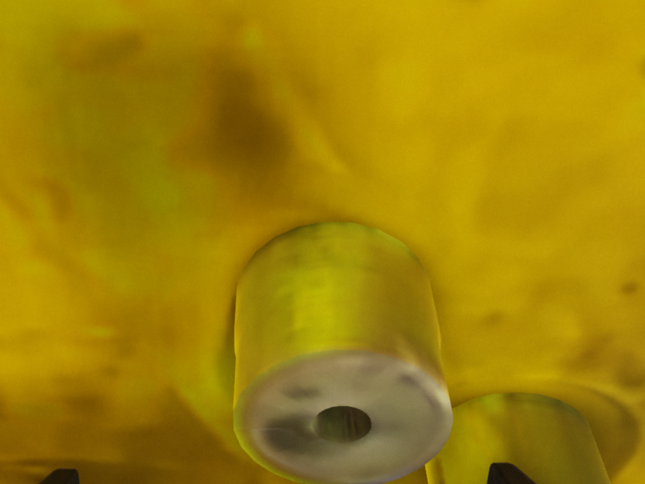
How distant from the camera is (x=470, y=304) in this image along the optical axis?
13.2 centimetres

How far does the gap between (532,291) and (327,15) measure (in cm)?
5.8

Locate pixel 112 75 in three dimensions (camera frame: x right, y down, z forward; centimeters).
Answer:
(-2.9, -2.3, 10.4)

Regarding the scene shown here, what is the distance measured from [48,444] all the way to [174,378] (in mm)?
31

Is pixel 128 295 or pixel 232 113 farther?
pixel 128 295

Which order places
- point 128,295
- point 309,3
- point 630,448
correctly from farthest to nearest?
point 630,448, point 128,295, point 309,3

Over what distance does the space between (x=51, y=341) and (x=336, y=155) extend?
0.061m

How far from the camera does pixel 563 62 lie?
10.4cm

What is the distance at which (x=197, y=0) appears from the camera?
98 millimetres

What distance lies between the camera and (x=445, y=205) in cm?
11.9

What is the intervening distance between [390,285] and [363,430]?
0.021m

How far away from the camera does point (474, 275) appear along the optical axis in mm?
128

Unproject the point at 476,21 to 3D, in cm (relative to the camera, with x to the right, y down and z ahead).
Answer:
(2.0, -2.8, 10.0)

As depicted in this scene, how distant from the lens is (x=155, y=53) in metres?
0.103

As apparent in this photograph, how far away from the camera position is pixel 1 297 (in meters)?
0.127

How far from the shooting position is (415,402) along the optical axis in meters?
0.110

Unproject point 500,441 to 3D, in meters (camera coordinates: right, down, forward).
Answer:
(0.031, 0.035, 0.140)

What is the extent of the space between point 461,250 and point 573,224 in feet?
0.056

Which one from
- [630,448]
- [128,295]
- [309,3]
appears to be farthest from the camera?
[630,448]

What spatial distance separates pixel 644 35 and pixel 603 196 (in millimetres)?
26

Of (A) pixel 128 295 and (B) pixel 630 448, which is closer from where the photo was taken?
(A) pixel 128 295

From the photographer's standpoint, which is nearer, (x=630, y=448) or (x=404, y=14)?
(x=404, y=14)

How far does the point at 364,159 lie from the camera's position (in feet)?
0.374
